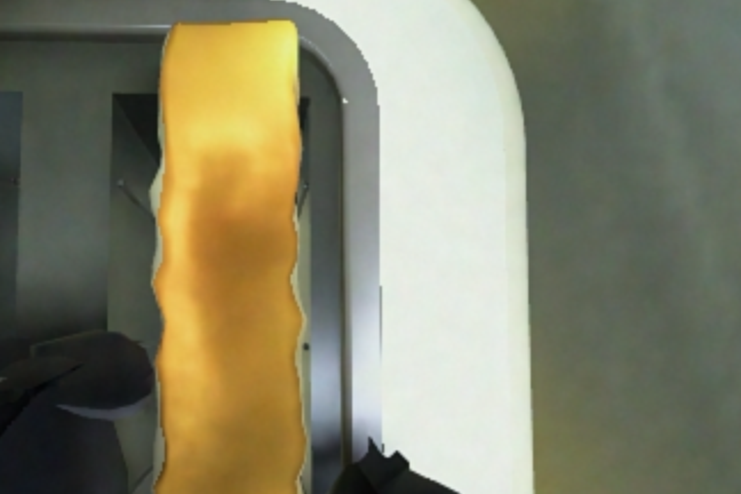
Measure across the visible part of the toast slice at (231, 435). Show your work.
True size ≈ 1.4 cm
Endpoints: (155, 436), (305, 435)
Size in the image = √((305 - 155)² + (436 - 435)²) = 150 px
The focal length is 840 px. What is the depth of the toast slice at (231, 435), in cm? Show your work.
Depth = focal length · true size / size in the image = 840 · 1.4 / 150 = 7.8 cm
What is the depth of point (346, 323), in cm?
11.1
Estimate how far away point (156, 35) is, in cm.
11.3
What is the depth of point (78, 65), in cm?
11.5
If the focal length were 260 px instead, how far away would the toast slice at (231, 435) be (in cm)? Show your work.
Depth = focal length · true size / size in the image = 260 · 1.4 / 150 = 2.4 cm
